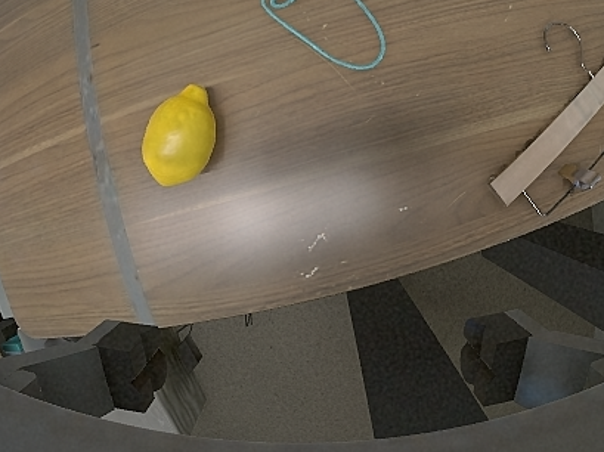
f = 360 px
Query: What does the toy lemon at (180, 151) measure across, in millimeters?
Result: 68 millimeters
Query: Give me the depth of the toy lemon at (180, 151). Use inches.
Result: 10.5 inches
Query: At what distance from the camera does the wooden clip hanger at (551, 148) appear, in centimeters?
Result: 28.9 centimeters
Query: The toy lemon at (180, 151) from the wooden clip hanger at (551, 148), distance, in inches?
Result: 13.1 inches
